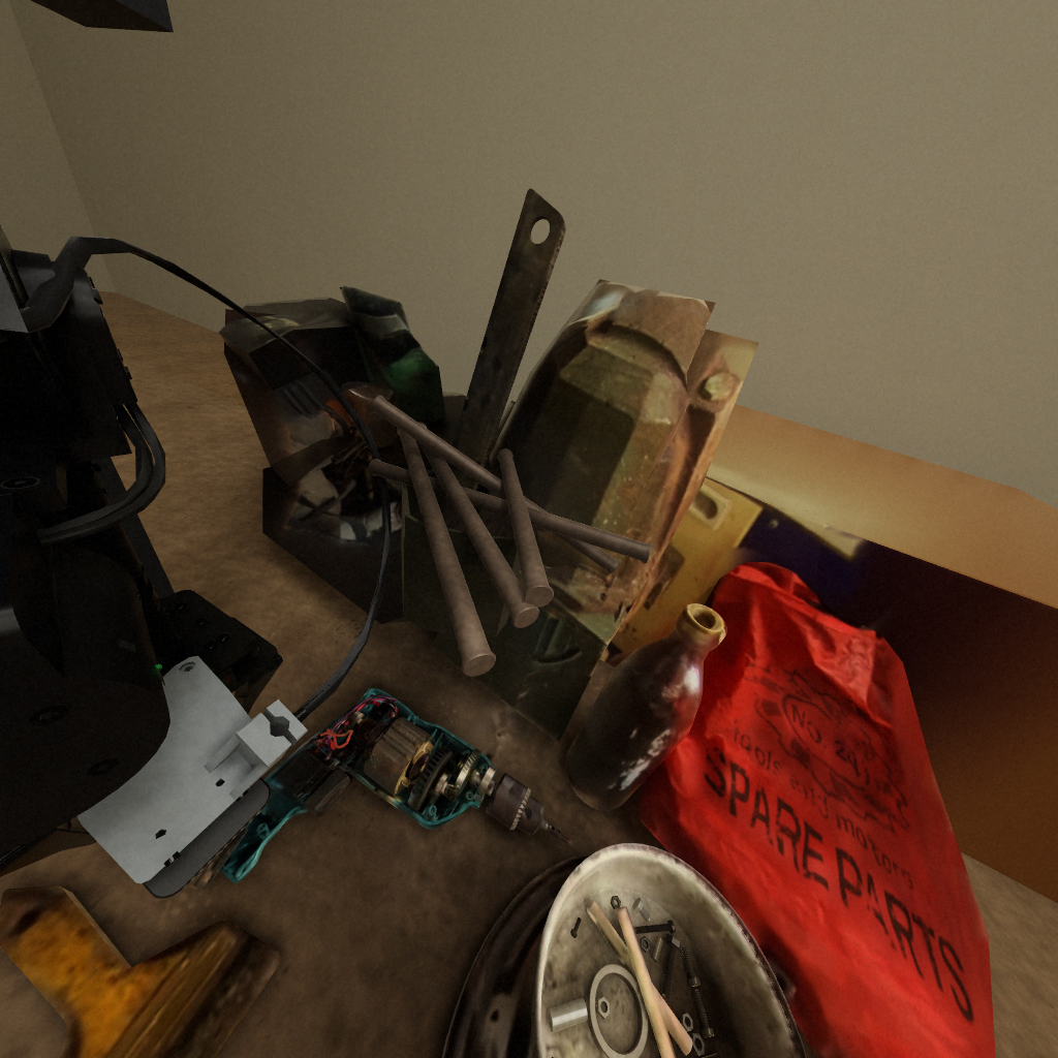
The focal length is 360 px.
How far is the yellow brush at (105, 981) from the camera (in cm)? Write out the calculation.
Physical size ≈ 14.8 cm
Endpoints: (14, 963), (248, 1010)
Apparent size = √((248 - 14)² + (1010 - 963)²) = 239 px
Distance = focal length · physical size / apparent size = 360 · 14.8 / 239 = 22.3 cm
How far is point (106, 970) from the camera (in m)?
0.228
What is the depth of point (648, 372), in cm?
22.5
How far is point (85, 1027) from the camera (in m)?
0.211
